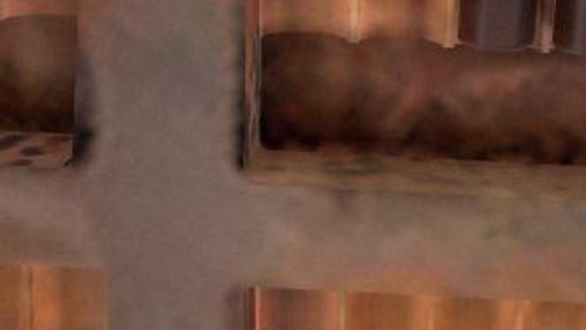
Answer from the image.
Operator: Please report the distance between the lens and point <525, 131>. (in cm)
Robot: Estimated at 23.6 cm.
Operator: What is the depth value of point <383, 2>, in cm?
Robot: The camera is 22.7 cm from point <383, 2>.
Operator: Please tell me the depth of point <369, 120> as seen from the camera. (in cm)
Robot: That's 23.7 cm.
Operator: what depth is point <120, 37> at
(in cm)
Robot: 21.5 cm from the camera.
Operator: Depth reading at point <576, 89>, in cm?
Robot: About 23.4 cm.
Operator: Depth to point <265, 115>, please. (in cm)
Robot: Its depth is about 23.8 cm.
Operator: What's the length of the vector from point <525, 131> to point <576, 89>, in cm?
Robot: About 1.0 cm apart.
Operator: how far between point <120, 37> and point <369, 120>
(in cm)
Robot: Estimated: 4.3 cm.
